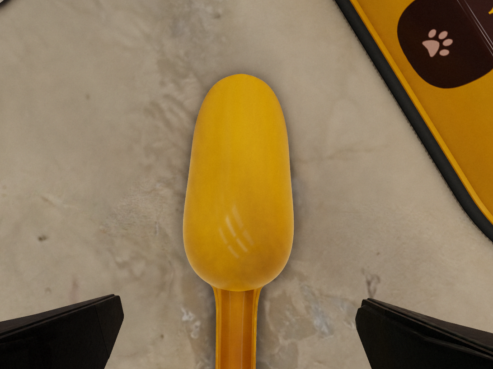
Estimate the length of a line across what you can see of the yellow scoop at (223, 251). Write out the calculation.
True size ≈ 5.1 cm
Edges: (185, 251), (290, 251)
Size in pixels = 290 - 185 = 105 px
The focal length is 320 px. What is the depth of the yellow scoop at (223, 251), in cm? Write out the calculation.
Distance from the camera = focal length * true size / size in pixels = 320 * 5.1 / 105 = 15.5 cm
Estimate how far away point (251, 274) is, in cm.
14.1
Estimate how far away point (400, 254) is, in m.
0.184
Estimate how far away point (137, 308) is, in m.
0.182
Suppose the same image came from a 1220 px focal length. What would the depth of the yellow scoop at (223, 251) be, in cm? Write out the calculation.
Distance from the camera = focal length * true size / size in pixels = 1220 * 5.1 / 105 = 59.3 cm
